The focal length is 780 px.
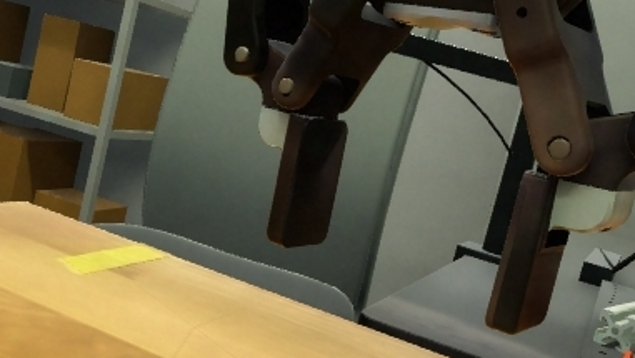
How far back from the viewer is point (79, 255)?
0.439 meters

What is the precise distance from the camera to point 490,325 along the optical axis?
0.183 meters

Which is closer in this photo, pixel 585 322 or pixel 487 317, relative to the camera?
pixel 487 317

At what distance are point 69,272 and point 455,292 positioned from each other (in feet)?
1.363

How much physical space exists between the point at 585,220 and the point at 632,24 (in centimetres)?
181.9

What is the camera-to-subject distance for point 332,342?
0.406 metres

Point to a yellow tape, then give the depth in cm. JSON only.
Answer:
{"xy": [132, 253], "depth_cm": 47.2}

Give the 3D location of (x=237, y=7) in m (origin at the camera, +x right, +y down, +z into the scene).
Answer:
(-0.023, -0.050, 0.224)

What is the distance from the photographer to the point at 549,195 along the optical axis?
0.176m

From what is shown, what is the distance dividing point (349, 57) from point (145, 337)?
0.615 feet

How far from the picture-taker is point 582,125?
0.555 feet

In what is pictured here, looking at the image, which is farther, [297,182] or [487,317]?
[297,182]

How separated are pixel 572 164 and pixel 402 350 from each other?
27.1 centimetres

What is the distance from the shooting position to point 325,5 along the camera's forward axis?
0.201 meters

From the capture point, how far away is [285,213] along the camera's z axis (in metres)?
0.217

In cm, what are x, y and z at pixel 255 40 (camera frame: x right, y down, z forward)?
(-1.8, -3.9, 22.0)

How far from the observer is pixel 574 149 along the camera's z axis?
169 mm

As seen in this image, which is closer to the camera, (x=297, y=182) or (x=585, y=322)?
(x=297, y=182)
